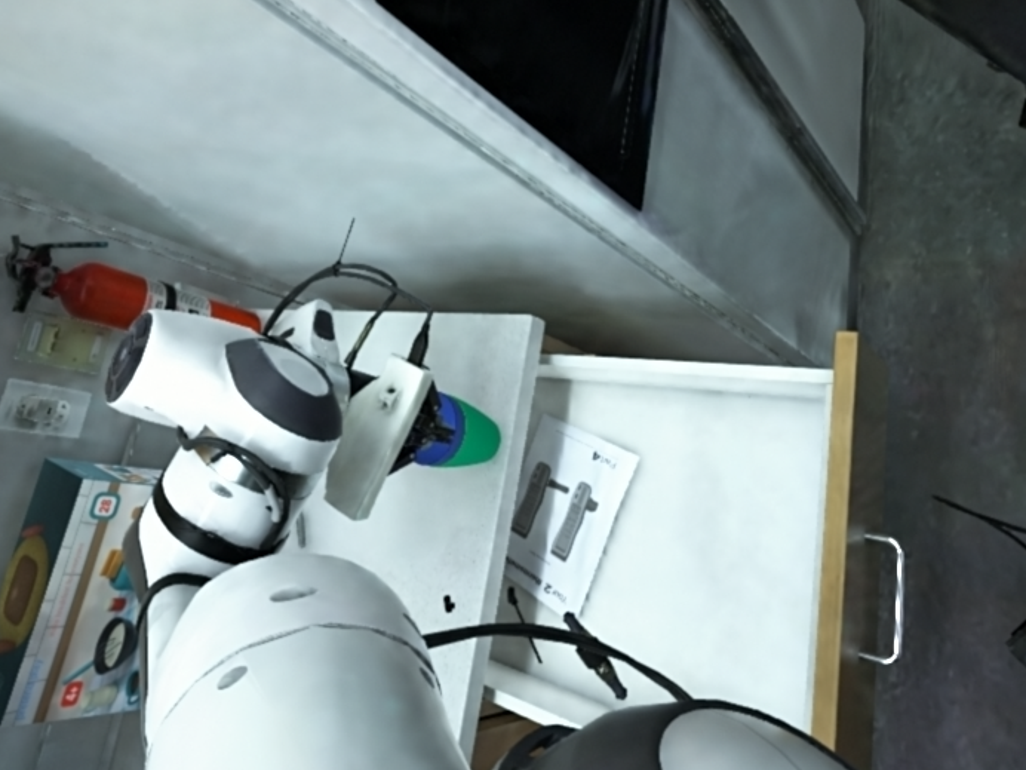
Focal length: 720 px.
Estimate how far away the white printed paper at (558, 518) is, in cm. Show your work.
Real size ≈ 21.0 cm
Endpoints: (530, 592), (591, 434)
Apparent size = √((591 - 530)² + (592 - 434)²) = 169 px
Distance from the camera = focal length · real size / apparent size = 720 · 21.0 / 169 = 89.5 cm
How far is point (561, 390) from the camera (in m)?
0.974
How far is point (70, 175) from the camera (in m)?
0.875
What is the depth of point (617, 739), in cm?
19.1
